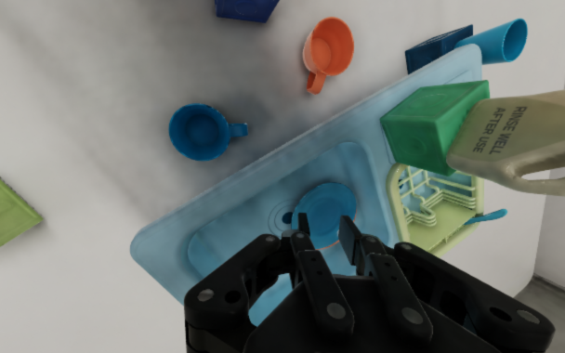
The blue utensil at (499,214): more than 540 millimeters from the lens or not?
Answer:
Nope.
Not the pixel distance, the real one: how far is the bottle at (518,141) from the surface at (376,56) in mm?
Answer:
About 217 millimeters, straight-line.
the depth at the bottle at (518,141) in mm?
Answer:
Close to 116 millimeters.
Can you tell if the yellow green dish rack at (449,229) is closer to the camera than the green building block at (418,124)?
Answer:
Nope.
Pick the farther one: the surface at (376,56) or the surface at (472,63).
Answer:
Looks like the surface at (376,56).
What's the distance from my viewpoint to the surface at (22,36) in mm?
Answer:
Estimated at 170 millimeters.
hey which is further back, the blue mug at (196,121) or the surface at (369,272)
Answer:
The more distant is the blue mug at (196,121).
Find the depth of the orange mug at (324,57). (in mm)
Answer:
I'd say 250 millimeters.
